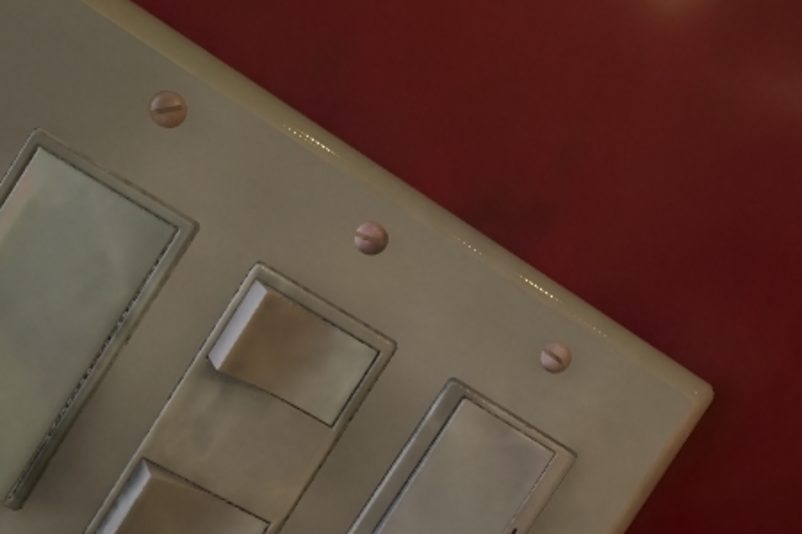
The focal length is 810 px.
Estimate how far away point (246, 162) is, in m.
0.154
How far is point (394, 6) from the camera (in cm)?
16.4
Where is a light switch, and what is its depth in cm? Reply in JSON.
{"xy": [198, 442], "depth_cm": 16.0}
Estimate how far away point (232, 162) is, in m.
0.154
